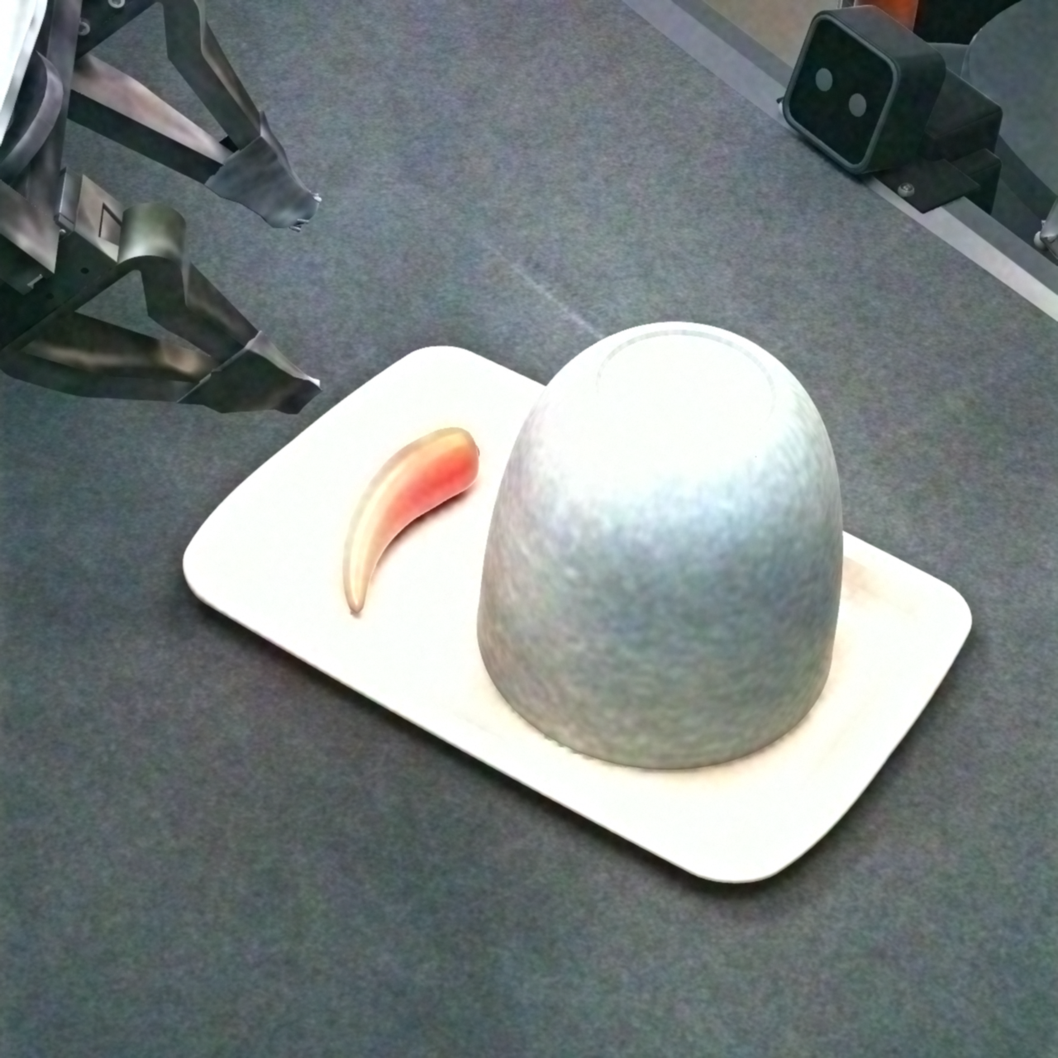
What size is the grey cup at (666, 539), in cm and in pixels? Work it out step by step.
True span ≈ 12.5 cm
Endpoints: (638, 767), (693, 323)
Span in the image = √((693 - 638)² + (767 - 323)²) = 447 px
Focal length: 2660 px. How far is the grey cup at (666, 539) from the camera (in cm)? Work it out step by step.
Distance from the camera = focal length · true span / span in the image = 2660 · 12.5 / 447 = 74.4 cm
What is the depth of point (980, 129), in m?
0.98
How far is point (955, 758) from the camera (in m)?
0.76
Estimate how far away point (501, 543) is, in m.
0.74
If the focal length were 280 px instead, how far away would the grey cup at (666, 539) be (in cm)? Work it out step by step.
Distance from the camera = focal length · true span / span in the image = 280 · 12.5 / 447 = 7.8 cm
